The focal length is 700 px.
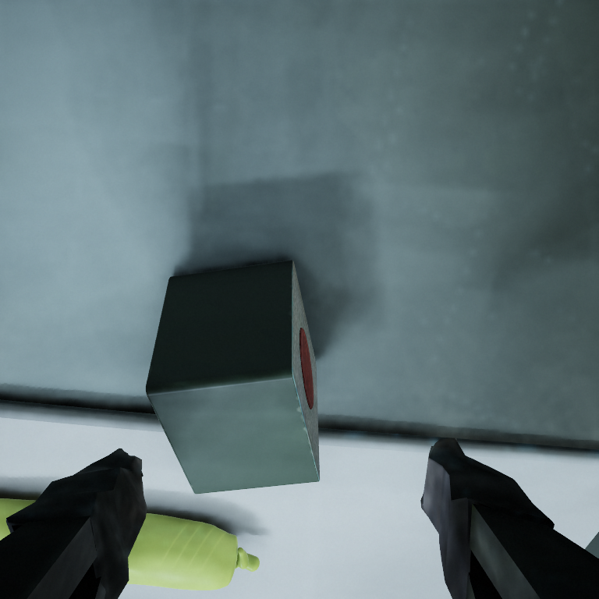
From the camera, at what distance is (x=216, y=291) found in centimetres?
15.5

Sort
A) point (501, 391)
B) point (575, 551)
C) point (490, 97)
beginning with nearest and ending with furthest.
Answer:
point (575, 551)
point (490, 97)
point (501, 391)

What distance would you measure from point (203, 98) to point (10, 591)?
0.298 feet

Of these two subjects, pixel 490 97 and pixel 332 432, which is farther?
pixel 332 432

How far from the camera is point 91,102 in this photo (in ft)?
0.445

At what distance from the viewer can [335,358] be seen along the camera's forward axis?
0.600 ft

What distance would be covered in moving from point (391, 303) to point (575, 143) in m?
0.055

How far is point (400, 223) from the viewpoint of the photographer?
0.507 feet

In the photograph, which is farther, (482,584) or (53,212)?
(53,212)

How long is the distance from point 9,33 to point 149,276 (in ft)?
0.195

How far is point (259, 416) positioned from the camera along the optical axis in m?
0.141

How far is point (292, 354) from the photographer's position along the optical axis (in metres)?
0.137

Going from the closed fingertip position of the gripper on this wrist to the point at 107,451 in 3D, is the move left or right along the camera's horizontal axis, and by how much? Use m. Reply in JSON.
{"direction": "left", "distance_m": 0.051}

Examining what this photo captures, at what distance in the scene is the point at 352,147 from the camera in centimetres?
14.2

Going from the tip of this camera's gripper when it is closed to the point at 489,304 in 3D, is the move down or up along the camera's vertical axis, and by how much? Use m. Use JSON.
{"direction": "up", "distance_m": 0.035}

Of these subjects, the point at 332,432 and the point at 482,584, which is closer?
the point at 482,584

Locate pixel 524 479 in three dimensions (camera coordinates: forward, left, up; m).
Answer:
(0.209, -0.067, -0.054)

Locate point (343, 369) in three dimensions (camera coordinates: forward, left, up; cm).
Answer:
(18.6, -1.2, -1.8)

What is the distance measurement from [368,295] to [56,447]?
99 millimetres

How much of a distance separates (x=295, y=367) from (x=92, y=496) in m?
0.044

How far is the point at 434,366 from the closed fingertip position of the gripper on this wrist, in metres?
0.053

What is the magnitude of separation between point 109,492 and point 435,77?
3.90 inches

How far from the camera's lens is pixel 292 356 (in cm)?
13.6

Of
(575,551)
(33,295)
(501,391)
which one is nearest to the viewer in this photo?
(575,551)

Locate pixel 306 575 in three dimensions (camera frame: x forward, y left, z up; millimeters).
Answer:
(246, -2, -97)

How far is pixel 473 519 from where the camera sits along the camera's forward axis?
0.126m

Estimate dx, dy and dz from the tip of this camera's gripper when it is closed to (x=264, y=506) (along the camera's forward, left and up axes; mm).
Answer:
(62, 8, -27)
